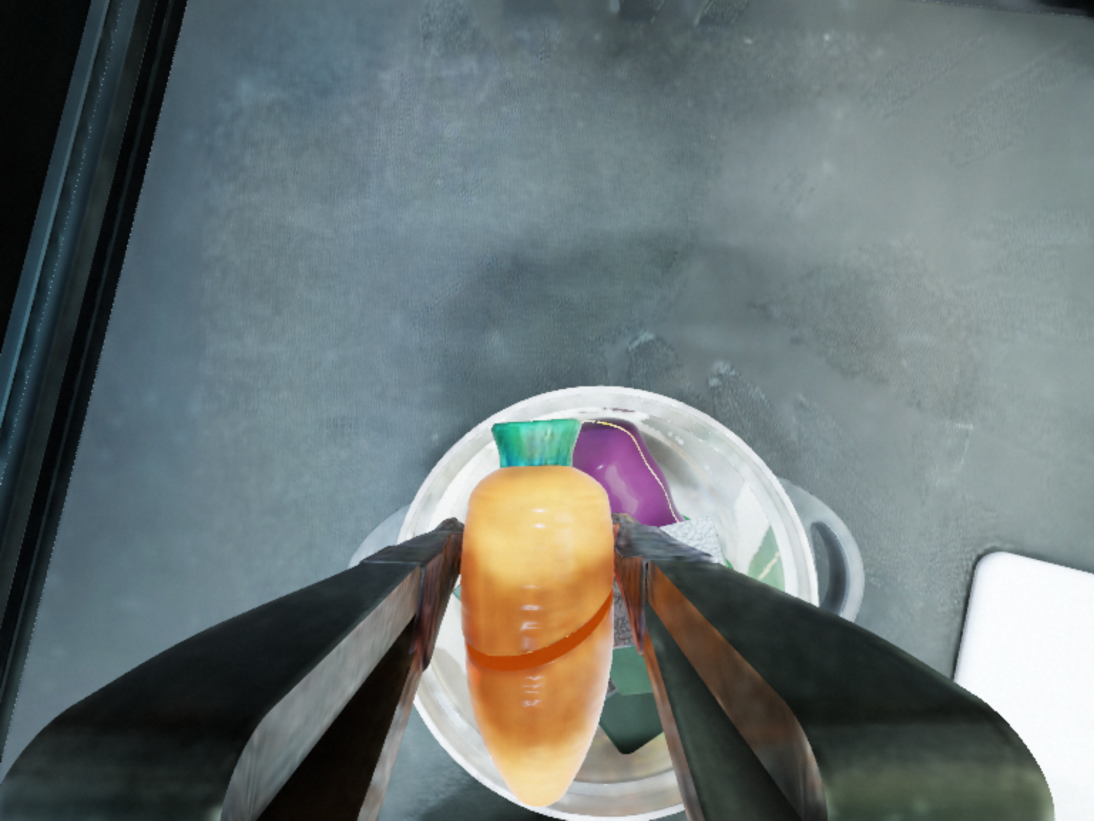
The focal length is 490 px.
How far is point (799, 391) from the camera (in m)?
0.192
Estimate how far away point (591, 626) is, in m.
0.101
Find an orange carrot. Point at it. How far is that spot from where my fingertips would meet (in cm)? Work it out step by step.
Where the fingertips would meet: at (538, 531), depth: about 12.3 cm
Orange carrot: at (527, 575), depth: about 9.4 cm
Forward = object depth - fingertip depth = 9.4 - 12.3 = -2.9 cm
Right of the fingertips: about -0.2 cm
Down from the fingertips: about 0.1 cm
Distance = sqrt(forward^2 + right^2 + down^2) = sqrt((-2.9)^2 + (-0.2)^2 + 0.1^2) = 2.9 cm
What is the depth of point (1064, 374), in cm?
18.9
